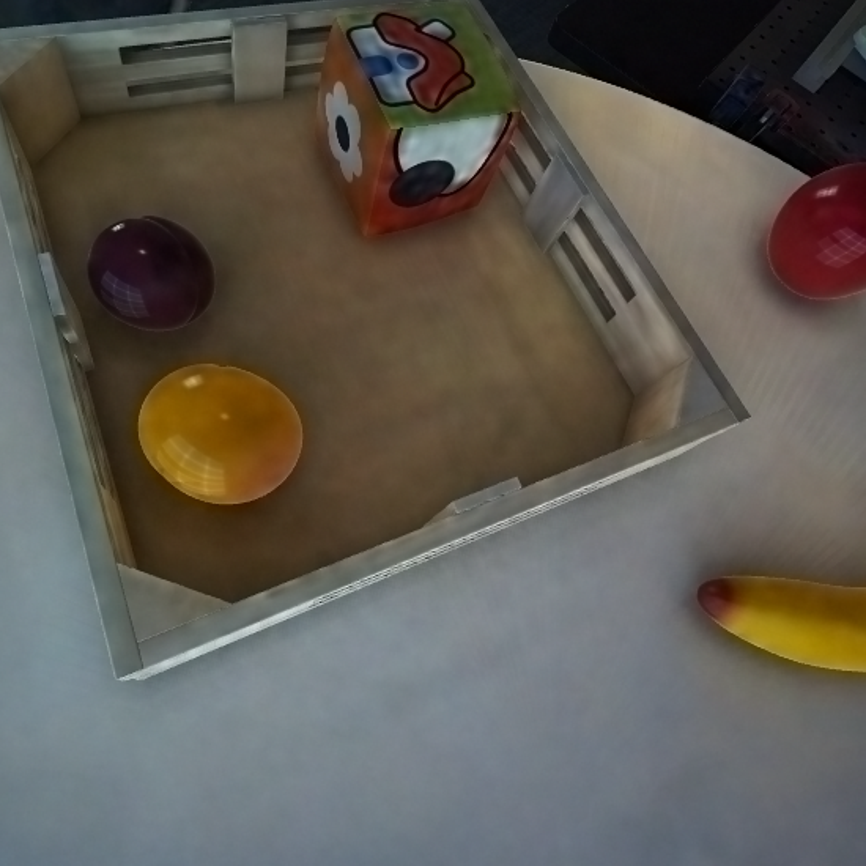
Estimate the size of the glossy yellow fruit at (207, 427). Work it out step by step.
Physical size ≈ 6.3 cm
Opposite edges: (146, 397), (292, 470)
Size in the image = √((292 − 146)² + (470 − 397)²) = 163 px
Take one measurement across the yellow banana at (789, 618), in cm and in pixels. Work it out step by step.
Physical size ≈ 3.4 cm
Opposite edges: (786, 657), (793, 579)
Size in the image = √((793 − 786)² + (657 − 579)²) = 78 px
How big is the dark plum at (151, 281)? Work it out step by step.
Physical size ≈ 5.0 cm
Opposite edges: (151, 215), (151, 330)
Size in the image = 330 − 215 = 115 px
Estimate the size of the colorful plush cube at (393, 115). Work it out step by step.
Physical size ≈ 10.9 cm
Opposite edges: (318, 142), (506, 76)
Size in the image = √((506 − 318)² + (142 − 76)²) = 199 px
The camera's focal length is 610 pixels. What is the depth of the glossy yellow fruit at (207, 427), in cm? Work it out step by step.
Distance = focal length × physical size ÷ size in the image = 610 × 6.3 ÷ 163 = 23.6 cm
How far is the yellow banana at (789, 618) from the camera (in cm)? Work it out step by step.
Distance = focal length × physical size ÷ size in the image = 610 × 3.4 ÷ 78 = 26.6 cm
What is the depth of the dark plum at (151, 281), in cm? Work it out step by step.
Distance = focal length × physical size ÷ size in the image = 610 × 5.0 ÷ 115 = 26.5 cm
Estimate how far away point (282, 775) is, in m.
0.237
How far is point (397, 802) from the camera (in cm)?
24.1
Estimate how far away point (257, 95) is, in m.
0.366
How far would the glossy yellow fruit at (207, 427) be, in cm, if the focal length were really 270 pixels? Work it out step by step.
Distance = focal length × physical size ÷ size in the image = 270 × 6.3 ÷ 163 = 10.4 cm
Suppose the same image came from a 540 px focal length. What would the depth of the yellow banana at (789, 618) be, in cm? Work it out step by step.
Distance = focal length × physical size ÷ size in the image = 540 × 3.4 ÷ 78 = 23.5 cm
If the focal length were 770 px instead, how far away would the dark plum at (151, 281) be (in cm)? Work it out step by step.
Distance = focal length × physical size ÷ size in the image = 770 × 5.0 ÷ 115 = 33.5 cm
